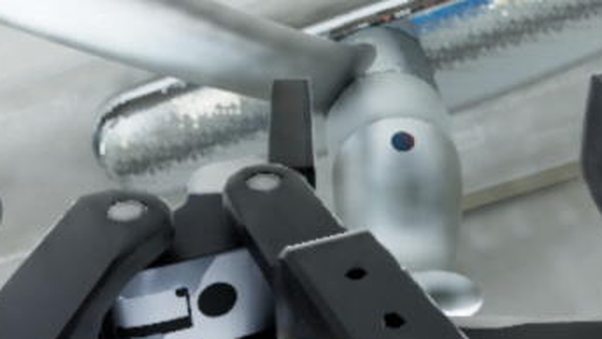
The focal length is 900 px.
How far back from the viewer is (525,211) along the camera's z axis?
43.2cm

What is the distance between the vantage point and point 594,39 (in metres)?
0.367

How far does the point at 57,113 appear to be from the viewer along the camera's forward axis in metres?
0.392

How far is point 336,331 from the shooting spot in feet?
0.294

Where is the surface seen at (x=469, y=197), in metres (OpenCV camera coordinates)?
(0.081, 0.013, 0.430)

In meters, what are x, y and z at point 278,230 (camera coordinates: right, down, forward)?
(-0.003, 0.008, 0.112)

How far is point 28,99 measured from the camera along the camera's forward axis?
39.0 centimetres

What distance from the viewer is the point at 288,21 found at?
37.3cm

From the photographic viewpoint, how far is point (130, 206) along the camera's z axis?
4.67 inches

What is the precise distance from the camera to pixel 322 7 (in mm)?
370

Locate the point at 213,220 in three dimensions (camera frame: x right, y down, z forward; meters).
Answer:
(-0.012, 0.007, 0.126)

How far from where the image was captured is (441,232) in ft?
0.895

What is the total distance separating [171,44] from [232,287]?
0.153 m
